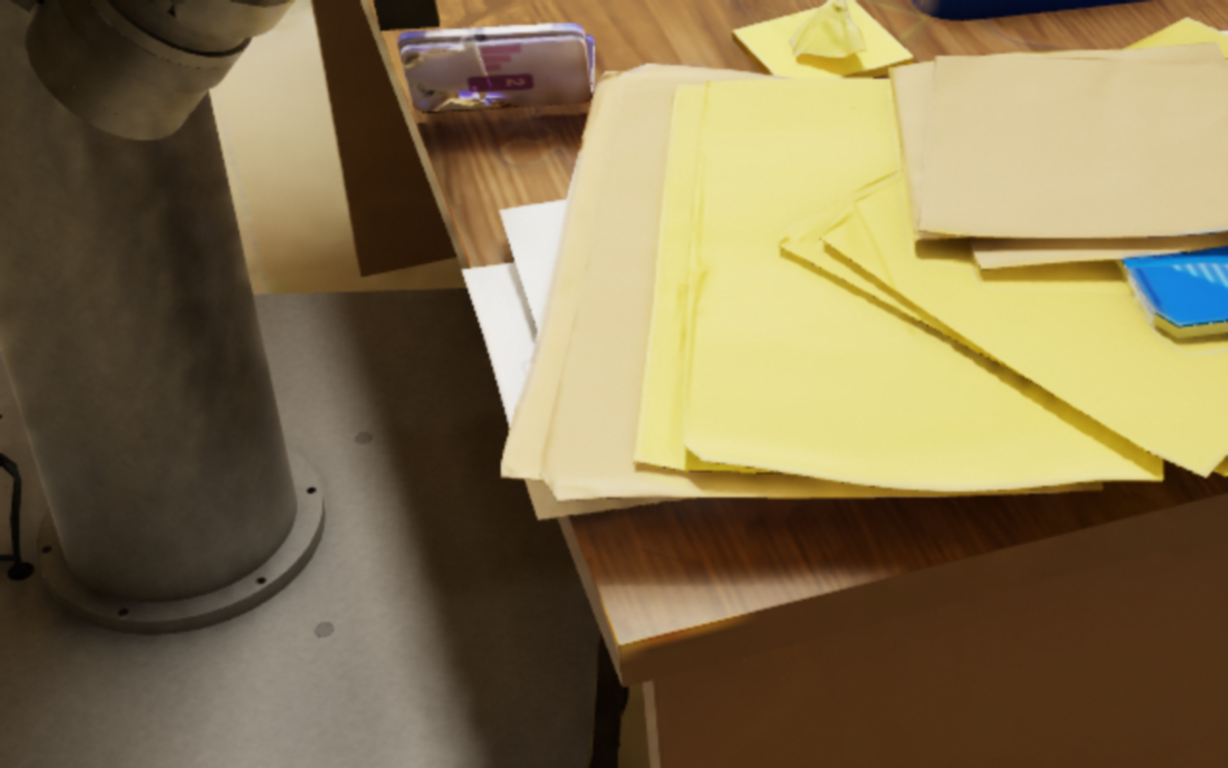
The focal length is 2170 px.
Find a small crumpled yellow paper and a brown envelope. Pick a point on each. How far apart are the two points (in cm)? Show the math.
Small crumpled yellow paper: at (839, 41), depth ≈ 120.4 cm
Brown envelope: at (1138, 127), depth ≈ 104.4 cm
Offset across the image ≈ 14.4 cm
Depth offset = 120.4 - 104.4 = 16.0 cm
Straight-line distance = √(offset across the image² + depth offset²) = √(14.4² + 16.0²) = 21.5 cm
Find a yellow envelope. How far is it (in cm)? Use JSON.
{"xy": [802, 231], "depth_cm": 101.4}
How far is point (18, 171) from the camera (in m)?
1.186
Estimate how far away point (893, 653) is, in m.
0.970
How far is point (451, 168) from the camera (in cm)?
116.8
